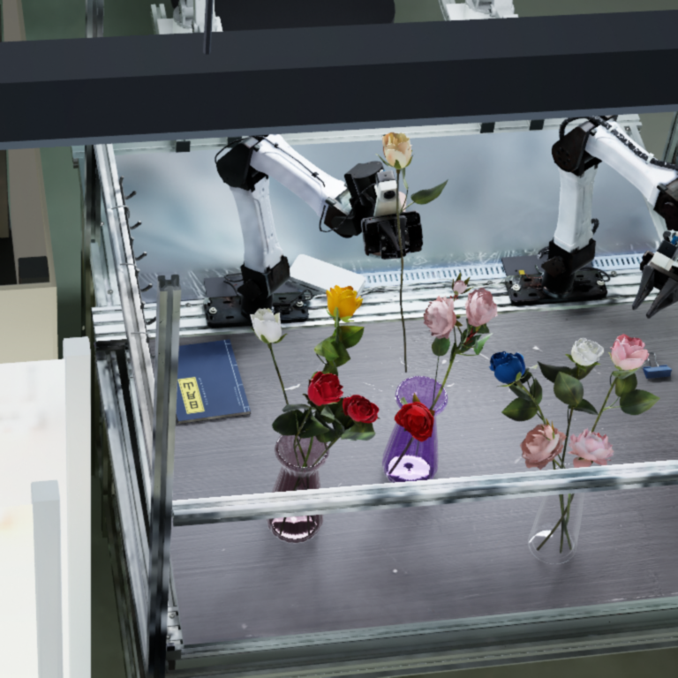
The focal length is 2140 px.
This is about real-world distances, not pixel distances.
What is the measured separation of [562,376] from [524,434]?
18.33 inches

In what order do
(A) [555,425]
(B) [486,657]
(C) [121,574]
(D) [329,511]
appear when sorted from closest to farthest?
(D) [329,511], (B) [486,657], (A) [555,425], (C) [121,574]

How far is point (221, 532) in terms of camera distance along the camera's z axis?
3841mm

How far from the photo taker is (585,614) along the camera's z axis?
12.561 ft

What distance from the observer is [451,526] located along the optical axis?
3895 millimetres

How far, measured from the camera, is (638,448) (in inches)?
159.82

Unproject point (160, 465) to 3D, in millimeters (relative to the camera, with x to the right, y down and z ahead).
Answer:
(-270, 191, 3236)

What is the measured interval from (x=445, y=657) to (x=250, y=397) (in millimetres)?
635

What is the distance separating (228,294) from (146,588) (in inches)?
27.04

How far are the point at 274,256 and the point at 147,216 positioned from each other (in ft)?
1.345

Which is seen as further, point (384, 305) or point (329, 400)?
point (384, 305)

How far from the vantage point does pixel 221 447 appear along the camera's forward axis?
3.974 meters

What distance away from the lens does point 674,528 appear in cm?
393.6

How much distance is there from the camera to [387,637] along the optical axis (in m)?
3.843

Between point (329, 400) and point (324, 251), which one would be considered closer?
point (329, 400)

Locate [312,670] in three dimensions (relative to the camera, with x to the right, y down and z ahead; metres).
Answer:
(-0.046, 0.581, 3.749)

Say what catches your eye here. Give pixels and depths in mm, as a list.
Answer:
- peach flower (396, 160): 3504 mm
- red flower (327, 387): 3477 mm
- clear vase (562, 532): 3793 mm
- large pale pink flower (546, 443): 3554 mm
- orange flower (347, 305): 3633 mm

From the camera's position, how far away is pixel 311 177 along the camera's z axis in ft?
12.598
